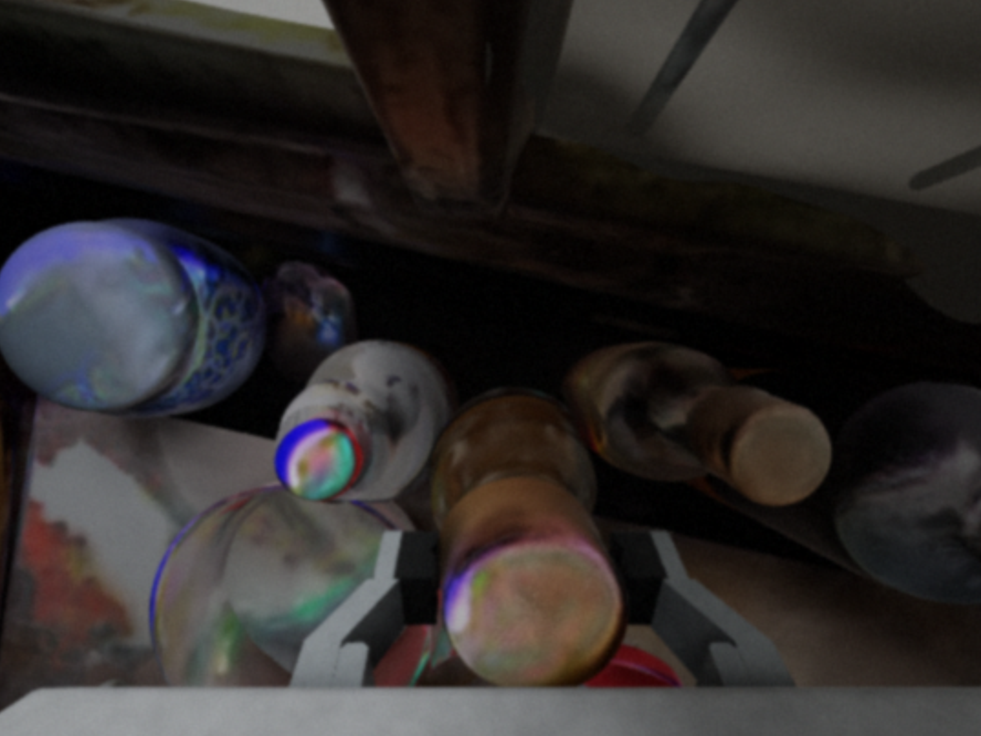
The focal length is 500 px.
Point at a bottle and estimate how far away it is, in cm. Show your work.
Position in the image: (622, 404)
Endpoints: (620, 469), (665, 343)
Size in pixels = √((665 - 620)² + (469 - 343)²) = 134 px
Actual size ≈ 6.7 cm
Depth = focal length × actual size / size in pixels = 500 × 6.7 / 134 = 25.0 cm
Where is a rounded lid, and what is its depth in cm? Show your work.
Position in the image: (55, 325)
Endpoints: (94, 223), (94, 412)
Size in pixels = 412 - 223 = 189 px
Actual size ≈ 10.3 cm
Depth = focal length × actual size / size in pixels = 500 × 10.3 / 189 = 27.2 cm
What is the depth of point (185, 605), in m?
0.31
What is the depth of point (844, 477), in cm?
19.0
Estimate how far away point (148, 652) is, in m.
0.39
